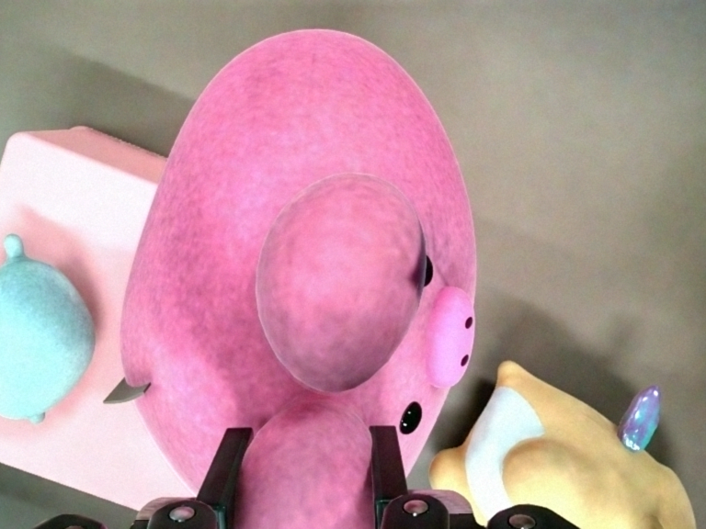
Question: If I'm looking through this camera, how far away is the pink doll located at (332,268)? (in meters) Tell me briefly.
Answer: Estimated at 0.104 meters.

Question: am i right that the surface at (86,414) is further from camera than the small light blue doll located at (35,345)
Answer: yep

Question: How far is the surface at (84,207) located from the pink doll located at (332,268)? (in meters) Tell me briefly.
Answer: Close to 0.337 meters.

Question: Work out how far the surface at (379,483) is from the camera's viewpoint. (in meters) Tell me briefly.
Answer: It's 0.126 meters away.

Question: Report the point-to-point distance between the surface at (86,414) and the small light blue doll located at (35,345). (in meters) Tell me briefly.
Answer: Around 0.089 meters, point to point.

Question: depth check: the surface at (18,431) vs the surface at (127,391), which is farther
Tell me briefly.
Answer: It would be the surface at (18,431).

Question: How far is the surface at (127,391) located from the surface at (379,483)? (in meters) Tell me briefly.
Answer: approx 0.105 meters

